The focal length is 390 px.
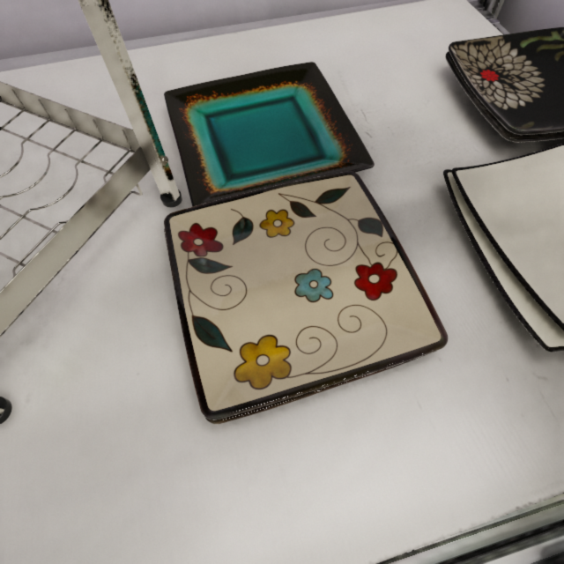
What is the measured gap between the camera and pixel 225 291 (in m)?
0.361

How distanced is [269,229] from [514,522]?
12.62 inches

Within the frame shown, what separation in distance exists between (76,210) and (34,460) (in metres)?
0.261

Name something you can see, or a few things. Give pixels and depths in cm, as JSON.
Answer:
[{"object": "silver metal dish rack", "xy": [129, 94], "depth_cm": 32.0}, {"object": "beige square plate", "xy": [249, 324], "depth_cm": 34.5}]

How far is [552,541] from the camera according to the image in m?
0.278

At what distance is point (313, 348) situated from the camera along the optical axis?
33.2 centimetres

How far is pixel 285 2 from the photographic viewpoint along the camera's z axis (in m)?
0.627

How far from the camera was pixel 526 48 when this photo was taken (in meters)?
0.543

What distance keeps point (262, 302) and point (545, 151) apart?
366 mm

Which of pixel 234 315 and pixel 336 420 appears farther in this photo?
pixel 234 315

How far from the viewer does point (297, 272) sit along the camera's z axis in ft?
1.216

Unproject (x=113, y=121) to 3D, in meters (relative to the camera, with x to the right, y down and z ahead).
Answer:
(-0.224, -0.214, 0.514)

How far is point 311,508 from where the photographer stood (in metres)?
0.291

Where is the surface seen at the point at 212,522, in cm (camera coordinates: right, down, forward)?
(-5.1, 17.8, 28.7)

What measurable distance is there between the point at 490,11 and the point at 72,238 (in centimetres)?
79.8

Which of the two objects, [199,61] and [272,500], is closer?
[272,500]

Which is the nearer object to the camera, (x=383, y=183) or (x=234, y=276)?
(x=234, y=276)

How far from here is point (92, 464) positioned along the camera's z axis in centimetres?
30.7
